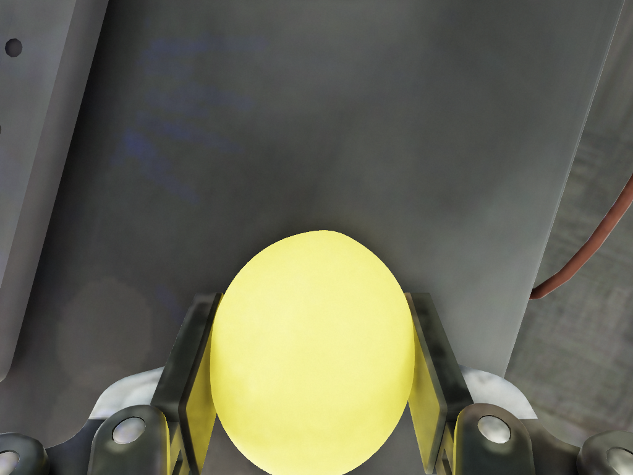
Can you estimate how far the point at [601, 276] is from the point at [1, 309]? (Unit: cm) Digits only.

98.2

Tell me the distance from the viewpoint to the point at [53, 267]. (Unit: cm) Digits only.

14.4

What's the distance from my viewpoint to the yellow rounded toy at [306, 376]? (Unit: cm) Digits only.

8.2

